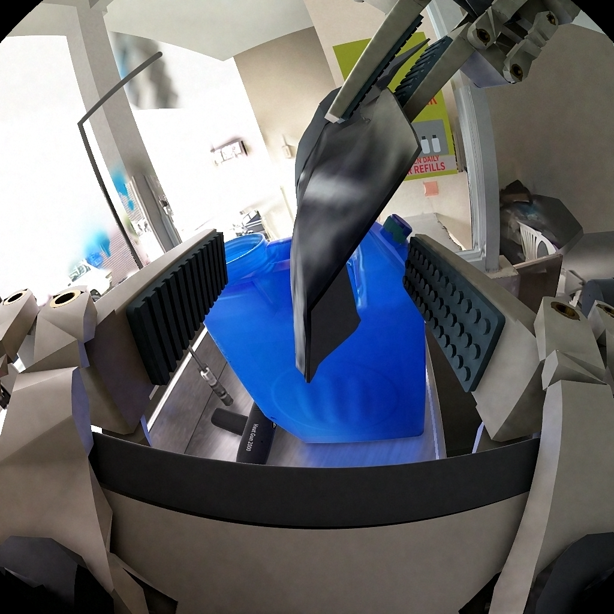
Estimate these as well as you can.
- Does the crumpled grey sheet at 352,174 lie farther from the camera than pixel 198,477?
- yes
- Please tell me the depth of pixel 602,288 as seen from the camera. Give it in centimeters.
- Depth: 22.1 centimeters.
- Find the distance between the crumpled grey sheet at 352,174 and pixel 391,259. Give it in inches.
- roughly 10.1 inches
